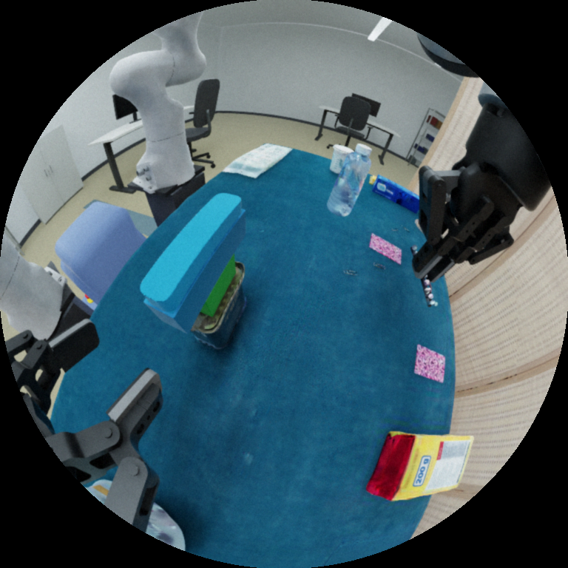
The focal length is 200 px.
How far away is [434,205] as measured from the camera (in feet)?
0.33

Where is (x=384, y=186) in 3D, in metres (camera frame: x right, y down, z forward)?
(0.335, -0.326, 0.537)

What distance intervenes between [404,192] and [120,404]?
0.76 m

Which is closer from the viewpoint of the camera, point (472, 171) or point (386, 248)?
point (472, 171)

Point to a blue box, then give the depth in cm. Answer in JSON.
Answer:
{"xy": [411, 203], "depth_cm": 54.1}

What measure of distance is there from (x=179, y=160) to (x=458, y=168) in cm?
56.1

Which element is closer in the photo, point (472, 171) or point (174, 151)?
point (472, 171)

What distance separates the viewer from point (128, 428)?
0.161 ft

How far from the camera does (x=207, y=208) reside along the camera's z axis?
0.15 metres

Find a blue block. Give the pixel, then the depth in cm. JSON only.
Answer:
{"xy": [208, 243], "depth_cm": 13.7}

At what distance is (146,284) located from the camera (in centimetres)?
10.9

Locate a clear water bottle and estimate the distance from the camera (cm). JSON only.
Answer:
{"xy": [342, 199], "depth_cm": 40.6}

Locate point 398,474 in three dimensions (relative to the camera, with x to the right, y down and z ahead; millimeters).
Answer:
(144, 240, 132)

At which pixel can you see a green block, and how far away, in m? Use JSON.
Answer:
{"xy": [220, 287], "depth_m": 0.190}

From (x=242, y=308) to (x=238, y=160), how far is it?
50.0cm

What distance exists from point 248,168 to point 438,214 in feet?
1.84

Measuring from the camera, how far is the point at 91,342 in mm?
82

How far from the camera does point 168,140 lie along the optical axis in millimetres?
330

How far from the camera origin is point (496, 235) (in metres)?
0.10

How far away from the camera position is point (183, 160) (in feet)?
1.34

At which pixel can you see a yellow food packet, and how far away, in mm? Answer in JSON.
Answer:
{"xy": [402, 464], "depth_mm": 139}

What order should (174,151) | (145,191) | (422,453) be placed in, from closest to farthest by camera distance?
(422,453) < (174,151) < (145,191)
